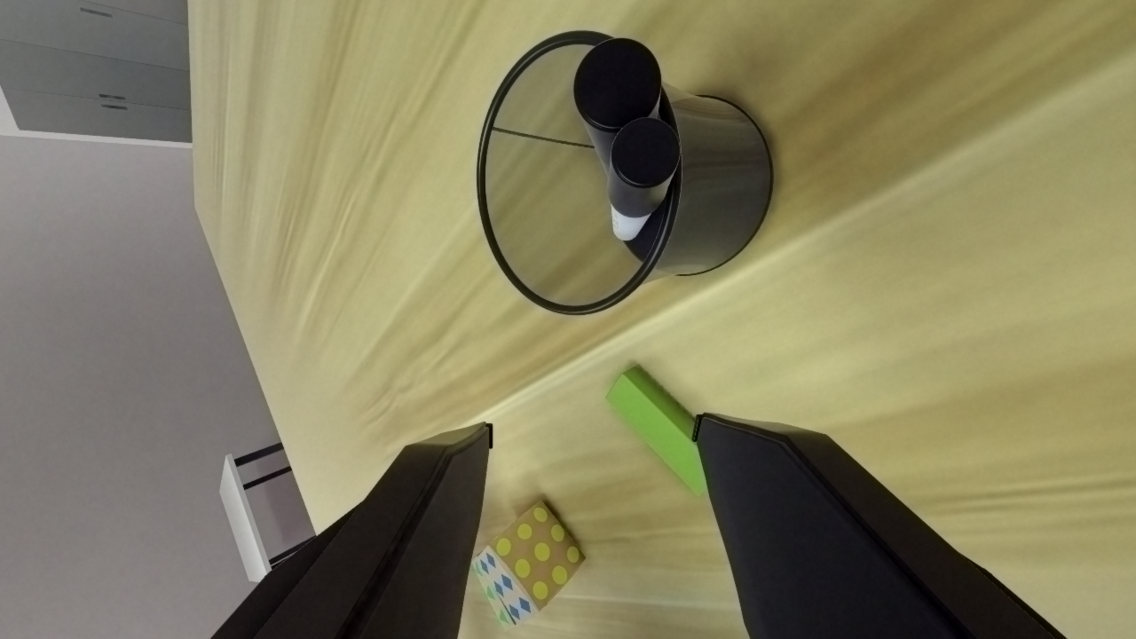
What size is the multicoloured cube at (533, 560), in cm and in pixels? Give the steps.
Real size: about 7.5 cm
Edge pixels: (488, 598), (567, 533)
Size in pixels = sqrt((567 - 488)^2 + (598 - 533)^2) = 102 px
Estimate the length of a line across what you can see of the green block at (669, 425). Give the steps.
Real size: about 2.7 cm
Edge pixels: (650, 445), (684, 412)
Size in pixels = sqrt((684 - 650)^2 + (445 - 412)^2) = 47 px
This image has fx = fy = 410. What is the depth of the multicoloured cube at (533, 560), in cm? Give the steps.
Distance = focal length * real size / size in pixels = 410 * 7.5 / 102 = 30.1 cm
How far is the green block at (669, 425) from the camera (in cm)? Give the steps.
Distance = focal length * real size / size in pixels = 410 * 2.7 / 47 = 23.6 cm
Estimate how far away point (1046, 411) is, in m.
0.136
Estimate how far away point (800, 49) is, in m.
0.159
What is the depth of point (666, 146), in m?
0.077
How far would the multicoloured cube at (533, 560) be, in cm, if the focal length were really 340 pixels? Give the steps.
Distance = focal length * real size / size in pixels = 340 * 7.5 / 102 = 25.0 cm
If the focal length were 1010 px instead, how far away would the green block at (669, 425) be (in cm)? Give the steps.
Distance = focal length * real size / size in pixels = 1010 * 2.7 / 47 = 58.0 cm
